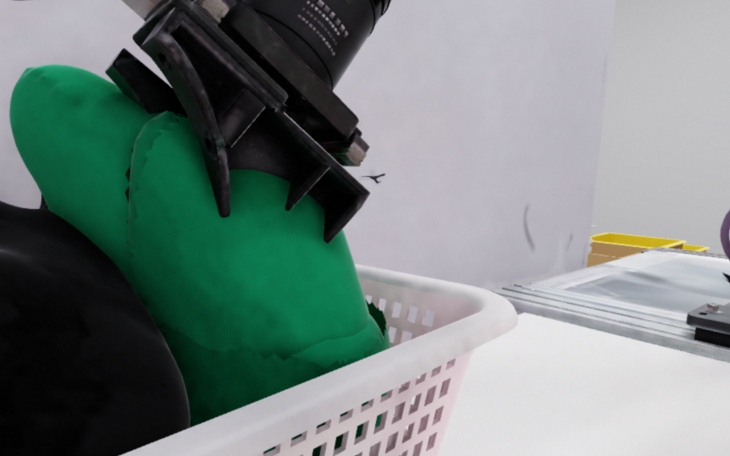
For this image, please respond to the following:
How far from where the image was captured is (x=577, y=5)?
77.4 cm

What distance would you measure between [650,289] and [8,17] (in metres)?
0.750

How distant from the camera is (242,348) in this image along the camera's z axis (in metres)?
0.188

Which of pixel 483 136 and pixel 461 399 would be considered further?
pixel 483 136

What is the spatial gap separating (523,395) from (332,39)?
0.977 ft

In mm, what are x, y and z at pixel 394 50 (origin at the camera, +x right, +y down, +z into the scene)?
(26, -175, 529)

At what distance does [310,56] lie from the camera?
21.0 centimetres

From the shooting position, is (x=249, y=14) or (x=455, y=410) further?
(x=455, y=410)

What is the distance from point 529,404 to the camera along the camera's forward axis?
379mm

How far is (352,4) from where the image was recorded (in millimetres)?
220

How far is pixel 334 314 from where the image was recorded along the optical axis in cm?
20.0

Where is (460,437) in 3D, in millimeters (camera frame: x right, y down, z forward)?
(58, 132, 327)

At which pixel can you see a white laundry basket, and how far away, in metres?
(455, 327), 0.197 metres

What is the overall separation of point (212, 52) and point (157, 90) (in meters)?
0.067

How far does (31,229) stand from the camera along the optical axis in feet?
0.699

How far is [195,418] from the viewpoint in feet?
0.675

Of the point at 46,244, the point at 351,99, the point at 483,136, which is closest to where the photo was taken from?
the point at 46,244

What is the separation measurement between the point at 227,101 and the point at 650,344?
1.595ft
